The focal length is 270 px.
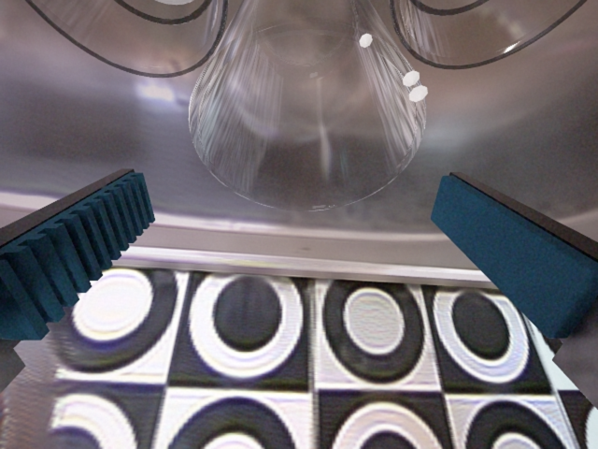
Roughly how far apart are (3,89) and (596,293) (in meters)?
0.256

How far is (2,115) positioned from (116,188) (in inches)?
6.11

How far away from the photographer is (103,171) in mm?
161

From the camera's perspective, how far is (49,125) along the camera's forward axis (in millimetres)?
159

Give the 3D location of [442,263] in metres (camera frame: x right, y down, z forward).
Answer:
(0.114, 0.031, 0.216)

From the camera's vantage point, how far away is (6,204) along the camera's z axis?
0.484ft

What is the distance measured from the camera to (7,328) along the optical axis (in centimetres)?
4.5

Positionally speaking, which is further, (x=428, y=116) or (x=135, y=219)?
(x=428, y=116)

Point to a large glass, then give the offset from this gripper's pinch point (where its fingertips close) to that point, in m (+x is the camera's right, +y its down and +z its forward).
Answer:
[342,73], offset (0.023, -0.066, 0.046)

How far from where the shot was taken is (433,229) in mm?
177

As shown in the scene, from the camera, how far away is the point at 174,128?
17.3 cm

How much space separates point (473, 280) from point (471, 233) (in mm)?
198

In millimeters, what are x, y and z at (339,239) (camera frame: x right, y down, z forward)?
(27, 10, 180)

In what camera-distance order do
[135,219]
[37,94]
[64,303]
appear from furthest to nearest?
[37,94]
[135,219]
[64,303]

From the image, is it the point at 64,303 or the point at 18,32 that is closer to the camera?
the point at 64,303

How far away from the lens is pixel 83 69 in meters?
0.151

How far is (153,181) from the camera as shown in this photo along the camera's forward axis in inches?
6.49

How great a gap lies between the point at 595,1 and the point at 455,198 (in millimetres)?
139
